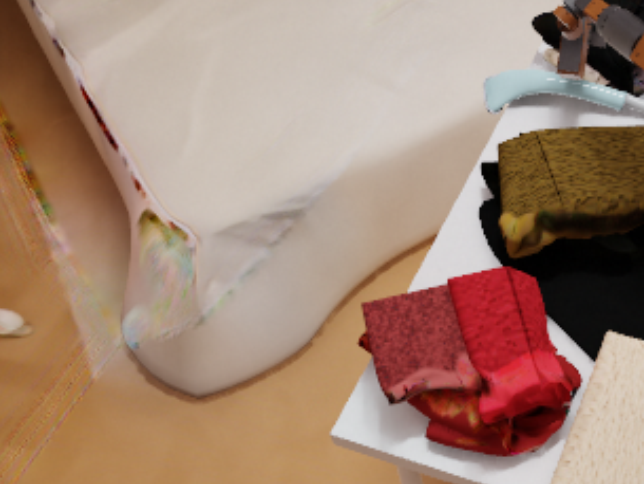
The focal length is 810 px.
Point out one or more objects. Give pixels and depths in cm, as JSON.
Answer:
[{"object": "olive brown sweater", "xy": [594, 176], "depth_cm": 134.0}, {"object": "red folded garment", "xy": [474, 324], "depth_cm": 120.1}]

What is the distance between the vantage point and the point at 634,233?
139.2 centimetres

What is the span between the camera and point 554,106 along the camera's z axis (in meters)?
1.69

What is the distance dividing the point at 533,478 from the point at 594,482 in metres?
0.10

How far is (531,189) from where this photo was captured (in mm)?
1354

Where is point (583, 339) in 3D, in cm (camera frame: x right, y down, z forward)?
(42.9, 15.5, 126.7)

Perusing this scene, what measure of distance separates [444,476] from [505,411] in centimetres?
15.5

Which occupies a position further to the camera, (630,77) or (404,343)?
(630,77)

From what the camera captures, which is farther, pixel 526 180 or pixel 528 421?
pixel 526 180

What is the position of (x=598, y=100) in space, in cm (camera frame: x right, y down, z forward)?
(56.8, -29.2, 163.1)

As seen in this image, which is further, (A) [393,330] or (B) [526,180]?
(B) [526,180]

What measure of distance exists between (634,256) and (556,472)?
1.486 ft

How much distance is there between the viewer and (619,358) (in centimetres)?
116.5

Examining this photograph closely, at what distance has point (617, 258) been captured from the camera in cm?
136.7

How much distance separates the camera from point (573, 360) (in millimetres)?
1255

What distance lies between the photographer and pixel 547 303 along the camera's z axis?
133.2cm

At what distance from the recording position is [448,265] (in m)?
1.45

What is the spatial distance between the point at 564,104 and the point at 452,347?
736 millimetres
